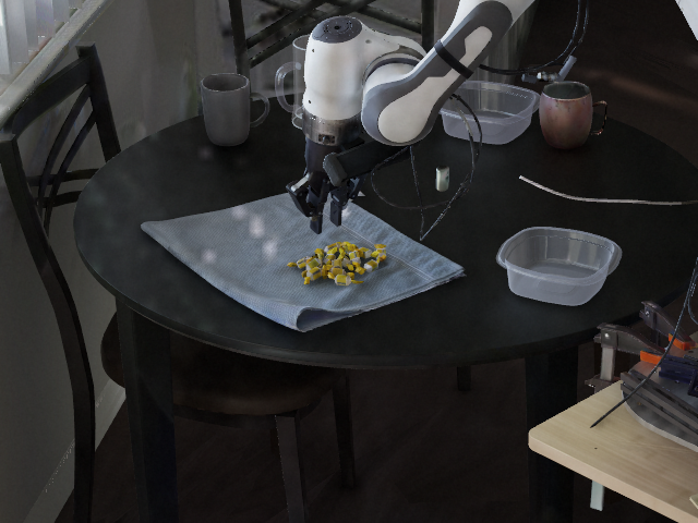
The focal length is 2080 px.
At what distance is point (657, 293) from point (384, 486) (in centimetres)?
106.1

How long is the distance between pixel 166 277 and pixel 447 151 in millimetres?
655

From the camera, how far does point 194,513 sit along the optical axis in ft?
12.884

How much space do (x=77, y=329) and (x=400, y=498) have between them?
0.809 m

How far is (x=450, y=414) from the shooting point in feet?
13.936

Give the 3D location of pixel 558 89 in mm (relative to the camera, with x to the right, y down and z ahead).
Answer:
(368, -301, 3635)

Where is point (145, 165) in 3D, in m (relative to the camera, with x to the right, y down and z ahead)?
(-0.351, -0.166, 3.578)

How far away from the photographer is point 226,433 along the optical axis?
164.96 inches

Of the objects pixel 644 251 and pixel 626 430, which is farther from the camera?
pixel 644 251

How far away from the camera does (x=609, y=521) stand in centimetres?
389.1

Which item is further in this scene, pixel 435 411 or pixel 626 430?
pixel 435 411

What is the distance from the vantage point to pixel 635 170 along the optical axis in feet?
11.535

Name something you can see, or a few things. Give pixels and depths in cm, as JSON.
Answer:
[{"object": "grey mug", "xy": [227, 131], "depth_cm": 362.2}, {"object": "clear bowl", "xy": [570, 279], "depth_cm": 302.7}, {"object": "copper mug", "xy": [564, 98], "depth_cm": 364.6}, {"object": "chair", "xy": [94, 87], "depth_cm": 373.6}]

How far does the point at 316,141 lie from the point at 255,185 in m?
0.515

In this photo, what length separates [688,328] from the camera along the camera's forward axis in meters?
4.571

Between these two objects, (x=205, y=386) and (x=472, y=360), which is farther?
(x=205, y=386)

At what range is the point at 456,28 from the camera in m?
2.816

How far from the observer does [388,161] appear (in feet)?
9.779
